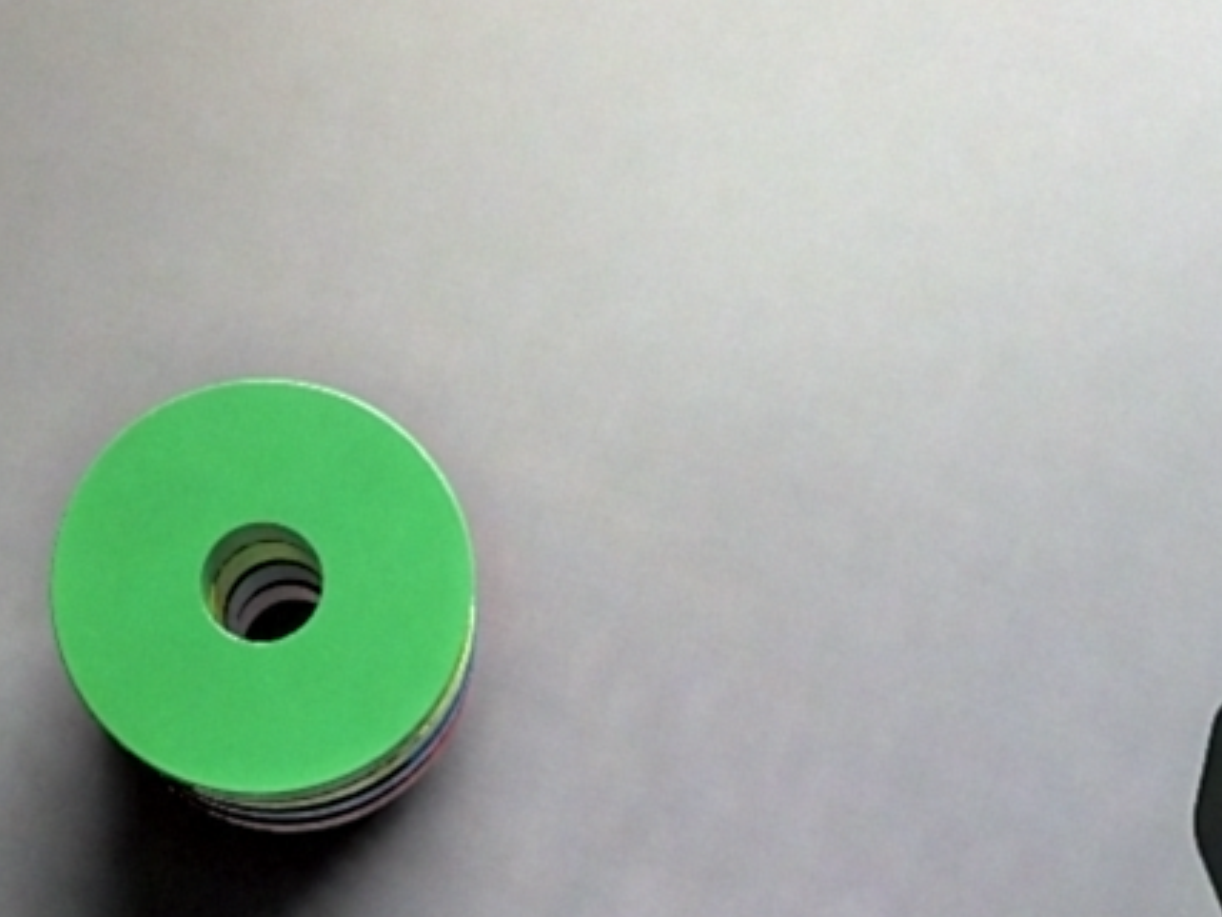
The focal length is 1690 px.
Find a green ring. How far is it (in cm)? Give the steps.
Location: (198, 489)
Edges: (264, 379), (264, 828)
Span in pixels = 828 − 379 = 449 px
Physical span ≈ 5.1 cm
Depth = focal length × physical span / span in pixels = 1690 × 5.1 / 449 = 19.2 cm
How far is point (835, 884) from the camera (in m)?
0.206
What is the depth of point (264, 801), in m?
0.182
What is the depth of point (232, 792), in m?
0.174
